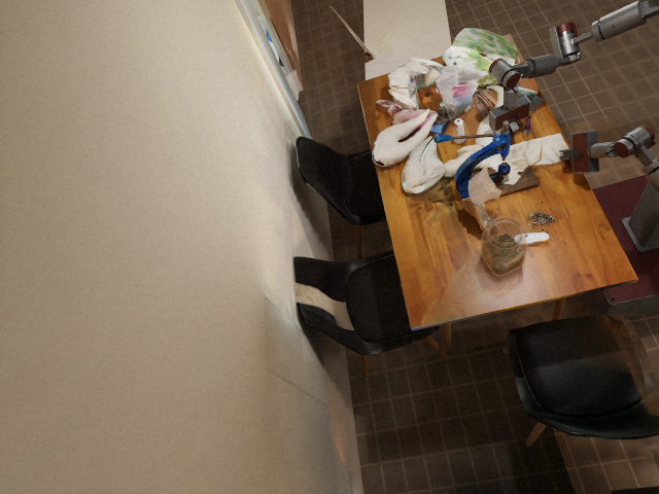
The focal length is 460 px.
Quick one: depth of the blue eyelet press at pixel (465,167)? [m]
1.72 m

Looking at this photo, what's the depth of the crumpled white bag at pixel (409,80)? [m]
2.09 m

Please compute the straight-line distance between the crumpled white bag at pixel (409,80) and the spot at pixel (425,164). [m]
0.43 m

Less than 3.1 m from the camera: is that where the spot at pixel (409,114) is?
yes

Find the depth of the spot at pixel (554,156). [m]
1.84 m

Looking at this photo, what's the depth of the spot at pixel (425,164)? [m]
1.95 m

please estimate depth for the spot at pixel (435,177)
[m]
1.90 m

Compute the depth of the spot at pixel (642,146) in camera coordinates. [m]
1.49 m

